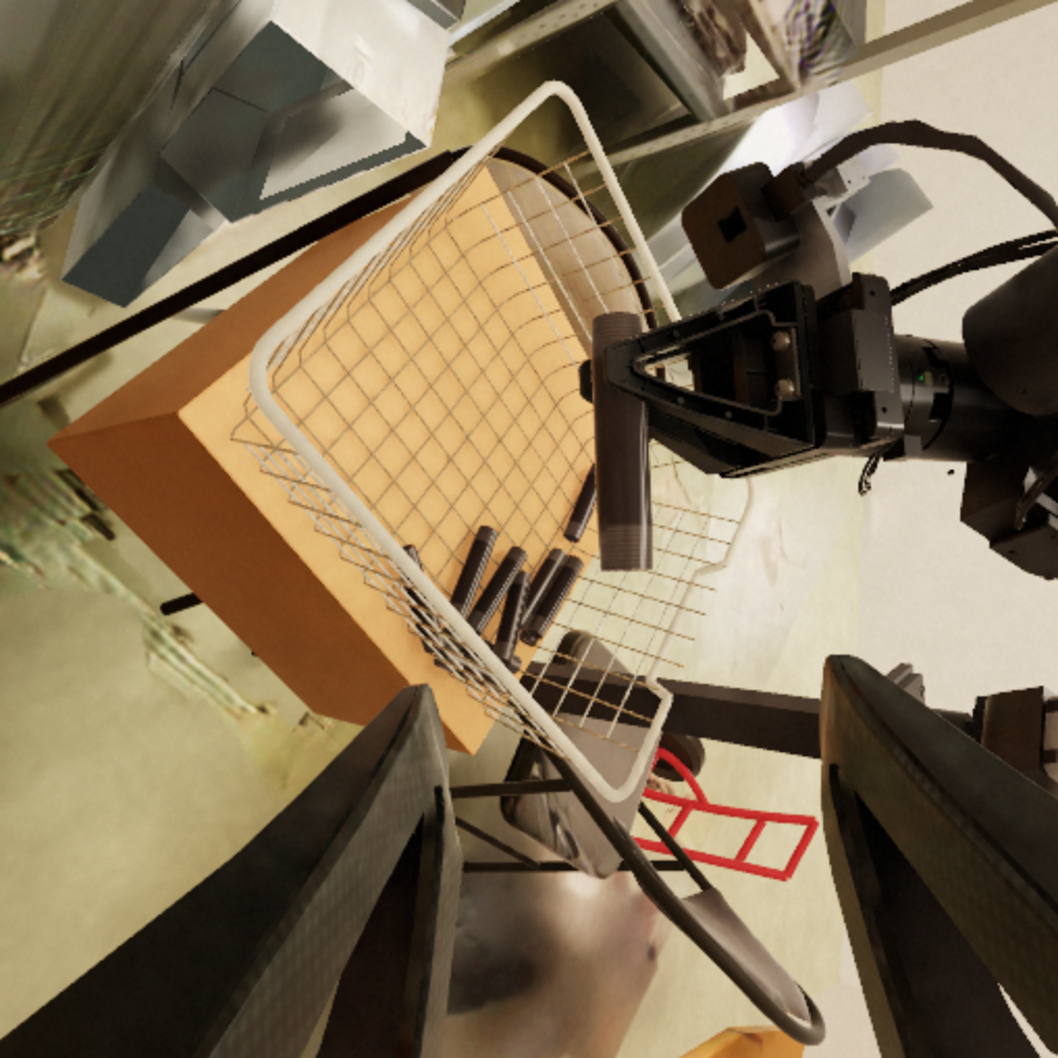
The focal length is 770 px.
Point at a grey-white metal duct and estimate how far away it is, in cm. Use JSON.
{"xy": [391, 94], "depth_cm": 71.8}
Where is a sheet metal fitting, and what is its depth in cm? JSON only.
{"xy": [131, 229], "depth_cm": 120.4}
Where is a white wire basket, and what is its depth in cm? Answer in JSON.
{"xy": [254, 377], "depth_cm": 42.2}
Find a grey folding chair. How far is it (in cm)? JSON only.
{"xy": [529, 807], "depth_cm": 126.0}
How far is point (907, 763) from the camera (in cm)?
6.7
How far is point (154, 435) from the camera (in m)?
0.58
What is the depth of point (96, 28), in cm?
66.3
